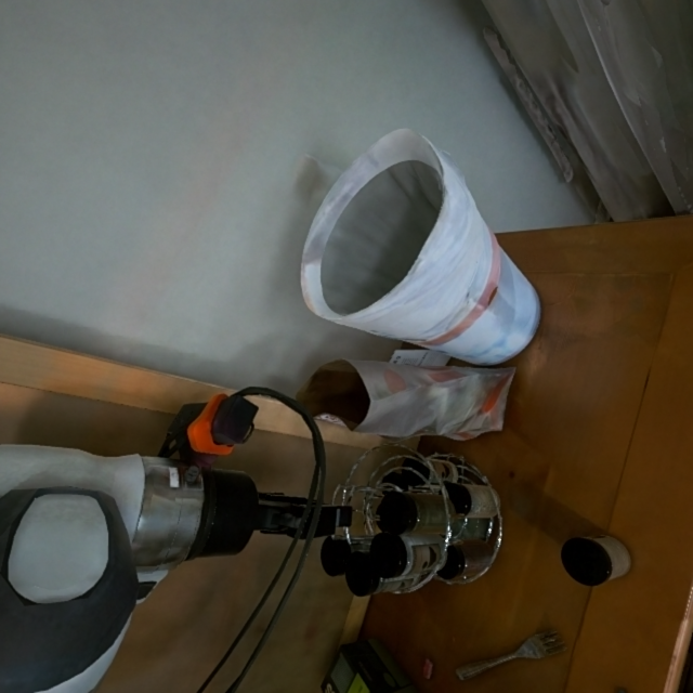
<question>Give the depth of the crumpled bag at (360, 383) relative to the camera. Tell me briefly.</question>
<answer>Roughly 60.6 cm from the viewpoint.</answer>
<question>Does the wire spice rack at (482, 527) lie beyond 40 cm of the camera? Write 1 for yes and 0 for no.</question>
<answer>1</answer>
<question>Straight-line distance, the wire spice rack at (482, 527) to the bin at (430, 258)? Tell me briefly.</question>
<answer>About 42.0 cm.</answer>
